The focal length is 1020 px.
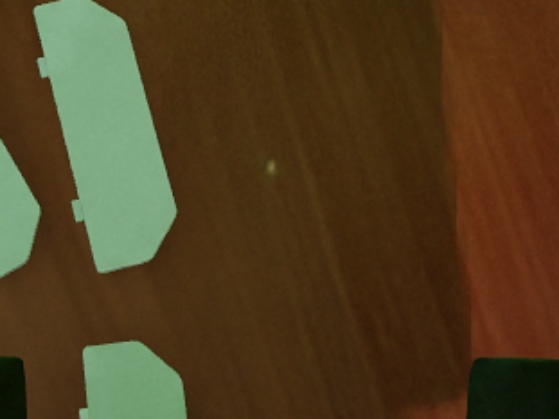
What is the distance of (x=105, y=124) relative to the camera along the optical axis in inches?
7.06

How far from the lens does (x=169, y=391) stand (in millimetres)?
168

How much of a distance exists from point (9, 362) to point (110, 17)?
0.408 ft

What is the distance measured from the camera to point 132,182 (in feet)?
0.581

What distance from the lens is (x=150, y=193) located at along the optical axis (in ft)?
0.580

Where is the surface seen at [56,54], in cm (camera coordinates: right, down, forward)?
(-4.0, -2.8, 18.2)

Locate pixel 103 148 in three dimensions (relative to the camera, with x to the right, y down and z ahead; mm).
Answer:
(-31, -11, 178)

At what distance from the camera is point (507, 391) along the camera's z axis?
2.79 inches

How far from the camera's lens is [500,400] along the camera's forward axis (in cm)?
7.2

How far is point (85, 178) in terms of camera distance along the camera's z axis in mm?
176

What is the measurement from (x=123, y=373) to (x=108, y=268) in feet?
0.059

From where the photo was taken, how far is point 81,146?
178 mm
